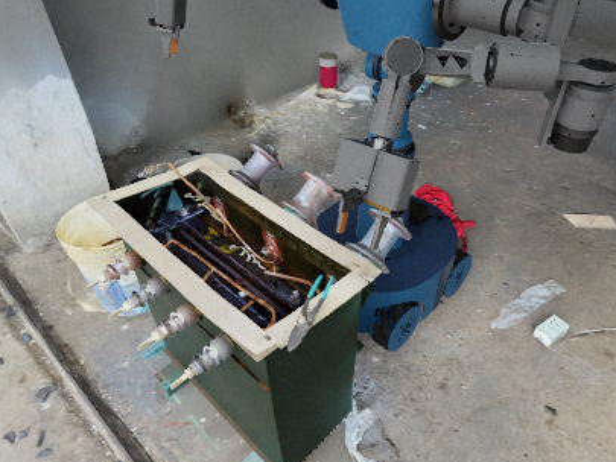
what depth is the plastic wrap at [353, 432] at
(in centimeters) Spell it out.

One hundred thirty-four centimetres.

what depth is point [400, 2] at
(in centimeters) Spell it out.

One hundred centimetres.

what depth is the pale socket box at [551, 329] at
(in centimeters) Spell it out.

One hundred fifty-five centimetres.

what depth is point [356, 12] at
(in centimeters) Spell it out.

One hundred eleven centimetres.

what depth is point [523, 28] at
(in centimeters) Spell it out.

Eighty-seven centimetres.

what depth is point [522, 298] at
(in centimeters) Spell it out.

One hundred seventy-two centimetres.

